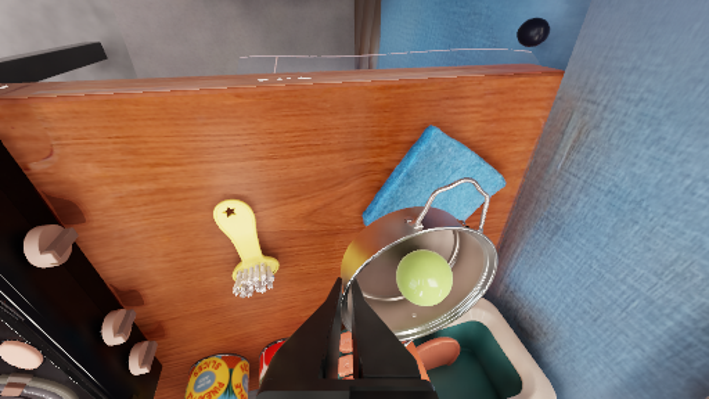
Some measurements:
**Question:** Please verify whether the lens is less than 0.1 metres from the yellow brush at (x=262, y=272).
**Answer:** no

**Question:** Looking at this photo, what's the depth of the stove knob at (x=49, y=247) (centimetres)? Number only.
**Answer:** 17.5

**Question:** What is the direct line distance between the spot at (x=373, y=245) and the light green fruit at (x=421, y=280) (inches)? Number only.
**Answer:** 1.4

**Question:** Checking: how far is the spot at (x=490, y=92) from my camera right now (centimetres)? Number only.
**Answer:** 23.6

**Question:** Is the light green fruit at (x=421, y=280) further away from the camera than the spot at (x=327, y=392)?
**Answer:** yes

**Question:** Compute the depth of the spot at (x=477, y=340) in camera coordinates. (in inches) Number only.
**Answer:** 15.5

